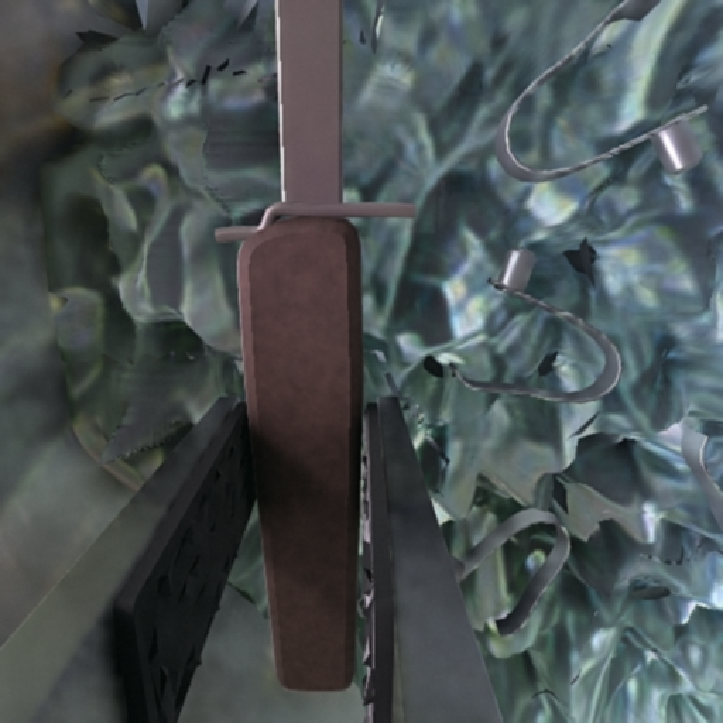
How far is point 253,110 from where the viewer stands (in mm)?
98

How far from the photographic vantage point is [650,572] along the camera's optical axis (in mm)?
127

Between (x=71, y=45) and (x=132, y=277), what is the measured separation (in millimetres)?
55

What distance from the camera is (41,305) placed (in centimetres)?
10.9

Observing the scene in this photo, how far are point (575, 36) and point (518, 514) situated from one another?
0.10 metres

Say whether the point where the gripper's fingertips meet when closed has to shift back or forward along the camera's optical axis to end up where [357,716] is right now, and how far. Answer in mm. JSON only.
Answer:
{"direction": "forward", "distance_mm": 32}

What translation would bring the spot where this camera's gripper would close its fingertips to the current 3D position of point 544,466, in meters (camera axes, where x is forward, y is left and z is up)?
(0.012, -0.052, -0.006)

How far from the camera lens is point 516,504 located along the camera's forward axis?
0.13 meters

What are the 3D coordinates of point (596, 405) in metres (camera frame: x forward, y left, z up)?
(0.108, -0.052, -0.010)

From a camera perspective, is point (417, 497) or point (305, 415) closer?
point (417, 497)

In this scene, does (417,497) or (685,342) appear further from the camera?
(685,342)

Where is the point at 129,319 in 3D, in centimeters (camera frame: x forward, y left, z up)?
(11.8, 5.6, 1.0)

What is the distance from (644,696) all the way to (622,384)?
105 mm

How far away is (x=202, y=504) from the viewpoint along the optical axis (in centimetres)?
6.6

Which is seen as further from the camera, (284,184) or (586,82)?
(586,82)

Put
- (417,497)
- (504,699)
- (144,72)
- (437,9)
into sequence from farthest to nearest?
(504,699) > (144,72) > (437,9) > (417,497)

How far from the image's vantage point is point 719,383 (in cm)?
10.5

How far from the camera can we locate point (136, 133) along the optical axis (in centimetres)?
10.8

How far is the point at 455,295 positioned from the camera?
9.9 centimetres

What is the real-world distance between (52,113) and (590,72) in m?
0.12

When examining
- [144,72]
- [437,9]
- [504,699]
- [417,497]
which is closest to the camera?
[417,497]

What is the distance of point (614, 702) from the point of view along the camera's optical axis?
0.463 feet

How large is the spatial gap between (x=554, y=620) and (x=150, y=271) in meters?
0.13

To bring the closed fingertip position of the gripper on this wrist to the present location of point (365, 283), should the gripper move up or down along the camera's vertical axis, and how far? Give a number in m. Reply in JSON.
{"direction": "up", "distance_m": 0.035}

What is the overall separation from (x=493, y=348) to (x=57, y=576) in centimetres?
10.3

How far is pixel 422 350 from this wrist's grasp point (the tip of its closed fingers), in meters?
0.03

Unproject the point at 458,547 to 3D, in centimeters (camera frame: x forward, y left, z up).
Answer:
(13.2, -2.6, -5.0)
